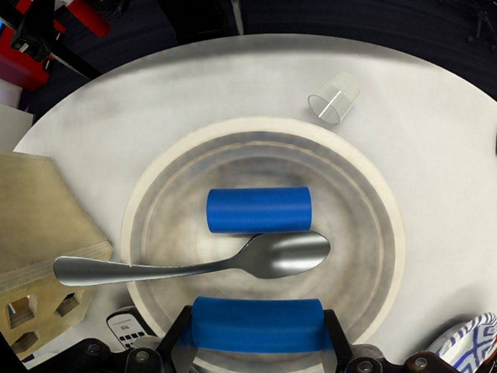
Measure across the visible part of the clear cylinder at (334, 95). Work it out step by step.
Actual size ≈ 2.6 cm
Edge pixels: (322, 83), (349, 110)
Size in pixels = √((349 - 322)² + (110 - 83)²) = 38 px
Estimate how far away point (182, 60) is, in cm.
16.4
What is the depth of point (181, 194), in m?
0.125
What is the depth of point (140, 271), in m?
0.095
